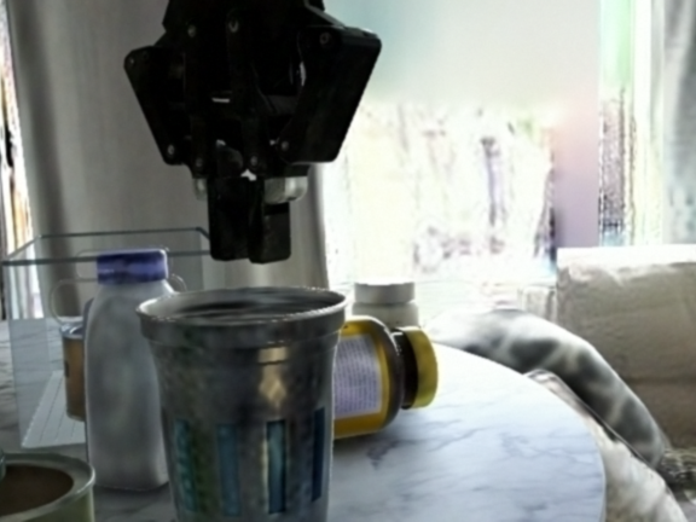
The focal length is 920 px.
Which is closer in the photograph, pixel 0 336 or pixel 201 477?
pixel 201 477

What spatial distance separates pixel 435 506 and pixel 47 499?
0.200 metres

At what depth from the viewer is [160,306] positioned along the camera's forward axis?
1.432 ft

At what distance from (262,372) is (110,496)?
0.650 feet

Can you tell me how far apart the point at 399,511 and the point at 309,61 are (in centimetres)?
24.7

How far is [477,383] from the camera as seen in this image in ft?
2.475

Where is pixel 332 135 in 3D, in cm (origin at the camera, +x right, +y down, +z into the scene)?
(-0.6, -5.2, 38.4)

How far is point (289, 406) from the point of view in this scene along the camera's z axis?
1.267 ft

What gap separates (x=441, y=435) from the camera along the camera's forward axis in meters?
0.616

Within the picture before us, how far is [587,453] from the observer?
1.864 feet

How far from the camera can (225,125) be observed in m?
0.426

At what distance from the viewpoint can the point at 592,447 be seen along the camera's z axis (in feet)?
1.901

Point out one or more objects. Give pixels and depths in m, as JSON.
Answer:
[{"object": "gray cup", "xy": [239, 358], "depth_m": 0.374}]

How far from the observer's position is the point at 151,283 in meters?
0.528

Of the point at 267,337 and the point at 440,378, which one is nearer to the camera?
the point at 267,337

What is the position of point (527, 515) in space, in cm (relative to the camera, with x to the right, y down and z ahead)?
(9.2, 13.1, 47.4)

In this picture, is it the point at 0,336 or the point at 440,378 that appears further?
the point at 0,336

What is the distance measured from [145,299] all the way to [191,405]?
148 millimetres
